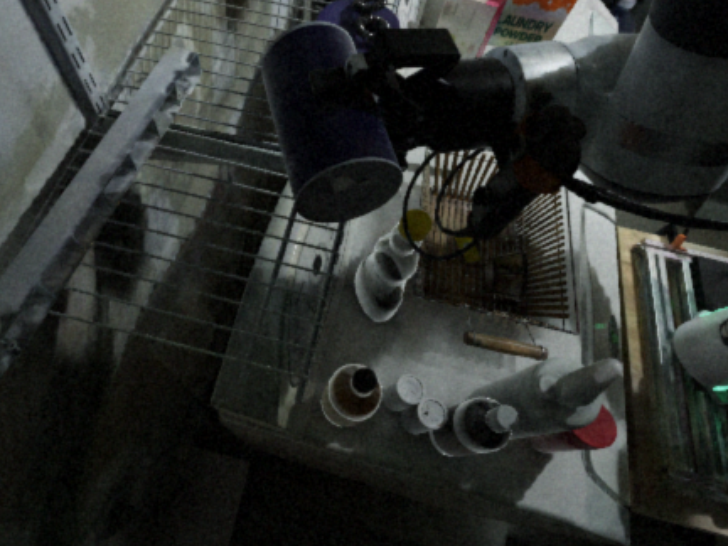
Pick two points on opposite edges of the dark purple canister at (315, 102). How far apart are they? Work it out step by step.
Actual size: about 15.9 cm
Edge pixels: (288, 28), (358, 217)
Apparent size = sqrt((358 - 288)^2 + (217 - 28)^2) = 202 px
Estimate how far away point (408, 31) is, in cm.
29.7
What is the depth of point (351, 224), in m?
0.766
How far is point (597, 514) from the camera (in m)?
0.645
